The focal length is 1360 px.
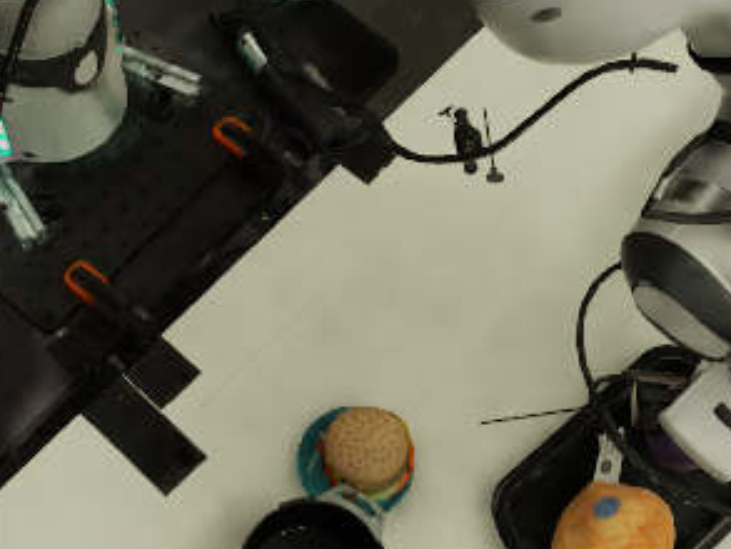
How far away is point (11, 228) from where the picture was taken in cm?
123.5

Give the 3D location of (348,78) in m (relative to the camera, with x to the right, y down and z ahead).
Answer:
(-0.019, -0.194, 1.373)

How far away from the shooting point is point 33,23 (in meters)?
1.067

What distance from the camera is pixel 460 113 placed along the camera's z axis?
40.94 inches

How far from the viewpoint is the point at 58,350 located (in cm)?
121.1

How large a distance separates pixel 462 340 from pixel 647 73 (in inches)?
13.42

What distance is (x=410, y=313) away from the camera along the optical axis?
122.0 centimetres

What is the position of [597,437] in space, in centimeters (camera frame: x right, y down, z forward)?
(19.6, 14.1, 118.6)

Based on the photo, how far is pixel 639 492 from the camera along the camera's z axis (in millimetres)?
1091

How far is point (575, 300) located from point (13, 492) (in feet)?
1.716

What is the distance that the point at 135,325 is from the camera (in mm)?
1196

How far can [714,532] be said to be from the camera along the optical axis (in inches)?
44.57

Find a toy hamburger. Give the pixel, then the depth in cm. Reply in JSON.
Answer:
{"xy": [353, 455], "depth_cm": 108.8}
